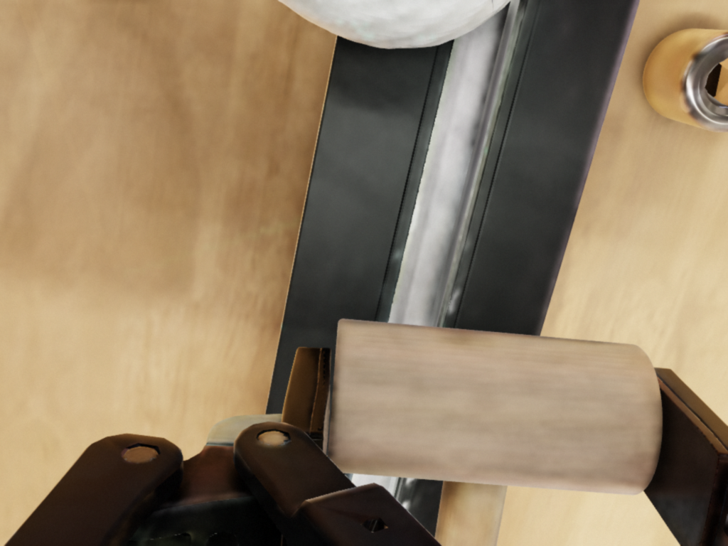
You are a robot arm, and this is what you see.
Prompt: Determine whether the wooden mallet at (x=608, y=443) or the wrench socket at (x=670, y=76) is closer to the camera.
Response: wooden mallet

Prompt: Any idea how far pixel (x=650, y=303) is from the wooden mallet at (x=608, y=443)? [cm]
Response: 13.2

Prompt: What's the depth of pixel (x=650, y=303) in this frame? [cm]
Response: 26.5

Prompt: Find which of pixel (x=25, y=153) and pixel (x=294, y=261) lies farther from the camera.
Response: pixel (x=25, y=153)

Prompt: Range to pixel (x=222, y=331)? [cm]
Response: 26.4

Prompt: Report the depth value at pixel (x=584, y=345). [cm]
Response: 15.7

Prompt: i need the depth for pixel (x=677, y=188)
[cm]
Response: 25.2

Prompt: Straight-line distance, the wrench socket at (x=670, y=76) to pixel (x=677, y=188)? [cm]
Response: 4.4

